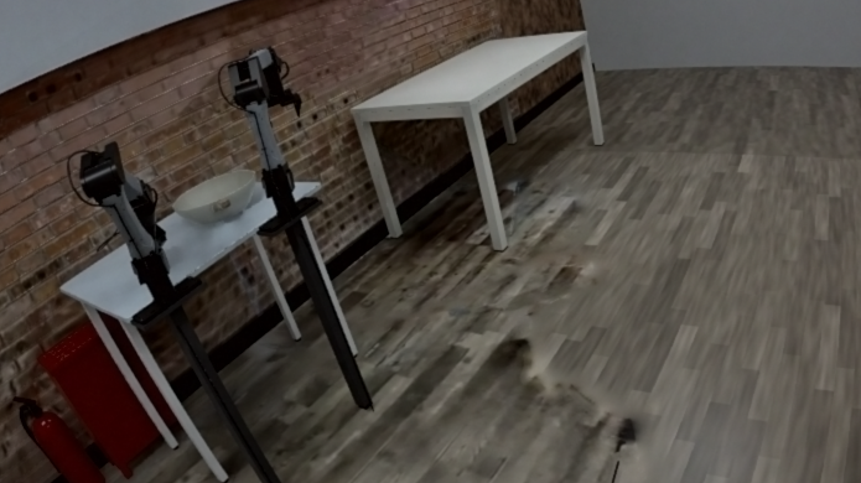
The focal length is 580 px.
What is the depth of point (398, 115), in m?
2.698
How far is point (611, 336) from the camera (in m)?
1.985
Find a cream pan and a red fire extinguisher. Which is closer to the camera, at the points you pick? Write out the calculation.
Cream pan: pixel (190, 206), depth ≈ 196.8 cm
Red fire extinguisher: pixel (52, 443), depth ≈ 170.3 cm
Depths: 170.3 < 196.8
Closer to the camera: red fire extinguisher
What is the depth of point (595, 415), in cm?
167.8
